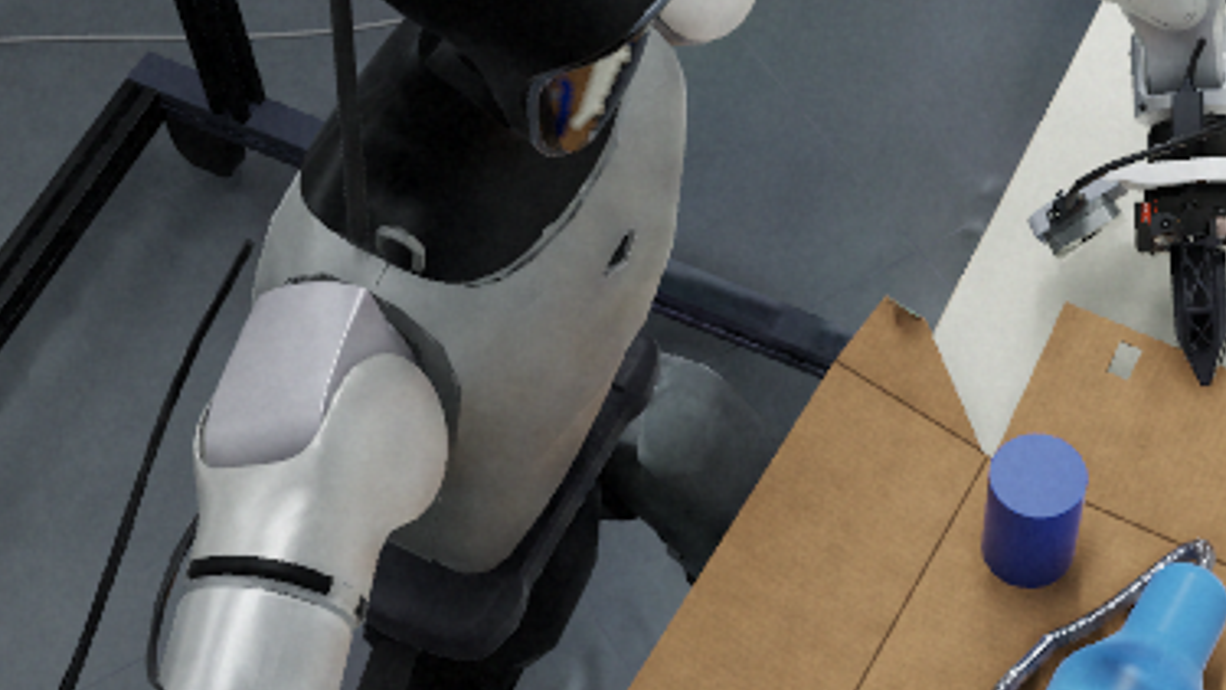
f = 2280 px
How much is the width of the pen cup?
roughly 0.049 m

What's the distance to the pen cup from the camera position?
roughly 1.173 m

